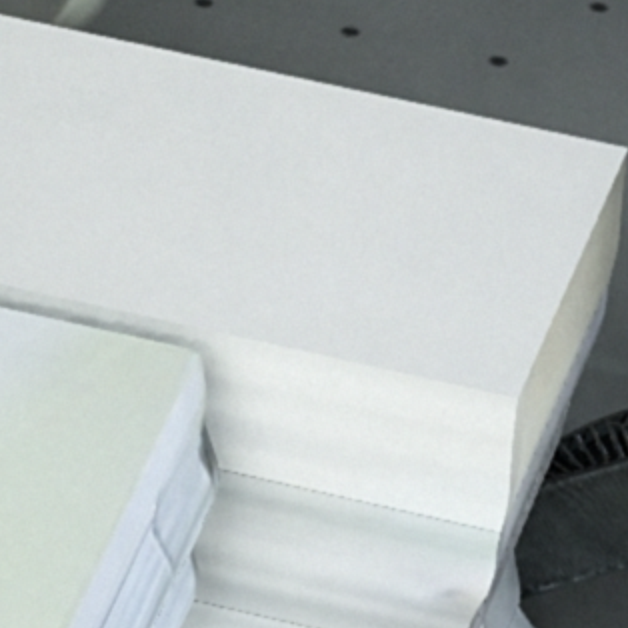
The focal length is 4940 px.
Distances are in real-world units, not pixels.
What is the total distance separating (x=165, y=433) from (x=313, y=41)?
1.309ft

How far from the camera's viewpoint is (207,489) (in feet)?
3.102

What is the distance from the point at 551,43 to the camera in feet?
4.317

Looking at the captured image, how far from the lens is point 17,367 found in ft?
3.043

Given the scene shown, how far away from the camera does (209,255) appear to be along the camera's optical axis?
97.2 centimetres

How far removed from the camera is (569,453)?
3.514 ft

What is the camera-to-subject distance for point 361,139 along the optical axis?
1.017 meters

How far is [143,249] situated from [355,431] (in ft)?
0.190

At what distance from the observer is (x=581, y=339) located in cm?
101.1

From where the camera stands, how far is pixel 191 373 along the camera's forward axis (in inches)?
36.71

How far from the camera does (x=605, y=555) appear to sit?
1068 millimetres

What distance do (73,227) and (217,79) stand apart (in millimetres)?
70

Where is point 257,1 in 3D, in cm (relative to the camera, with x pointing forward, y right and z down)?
(131.9, -1.5, -8.4)

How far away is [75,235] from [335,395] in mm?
65

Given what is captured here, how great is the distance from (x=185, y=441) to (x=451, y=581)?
0.068 metres

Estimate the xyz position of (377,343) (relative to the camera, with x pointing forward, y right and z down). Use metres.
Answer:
(0.952, 0.012, 0.006)

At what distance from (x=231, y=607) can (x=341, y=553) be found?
0.026 meters

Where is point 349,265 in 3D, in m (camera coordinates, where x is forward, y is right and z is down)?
(0.975, 0.007, -0.010)
